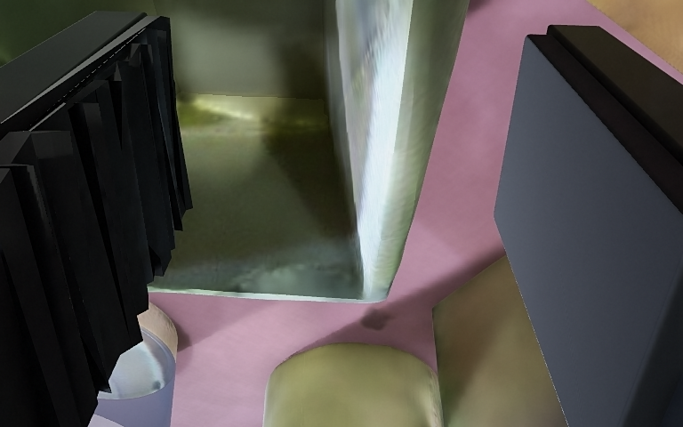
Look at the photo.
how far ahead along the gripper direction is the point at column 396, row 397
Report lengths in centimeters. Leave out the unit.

8.4

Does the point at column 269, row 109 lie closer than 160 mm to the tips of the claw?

yes

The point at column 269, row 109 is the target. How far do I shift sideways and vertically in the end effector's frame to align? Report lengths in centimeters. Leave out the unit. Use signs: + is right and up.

[-2.0, -2.3]

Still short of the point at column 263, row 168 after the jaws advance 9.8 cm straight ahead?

no

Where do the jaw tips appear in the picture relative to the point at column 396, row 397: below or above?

above

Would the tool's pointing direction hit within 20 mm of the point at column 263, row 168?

no

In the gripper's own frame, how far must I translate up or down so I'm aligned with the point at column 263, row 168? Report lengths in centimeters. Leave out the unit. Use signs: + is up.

-3.1

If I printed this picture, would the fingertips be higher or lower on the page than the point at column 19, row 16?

lower

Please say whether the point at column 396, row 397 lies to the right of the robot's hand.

yes

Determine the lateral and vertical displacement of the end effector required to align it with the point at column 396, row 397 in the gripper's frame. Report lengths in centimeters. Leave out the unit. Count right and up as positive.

[1.8, -14.5]

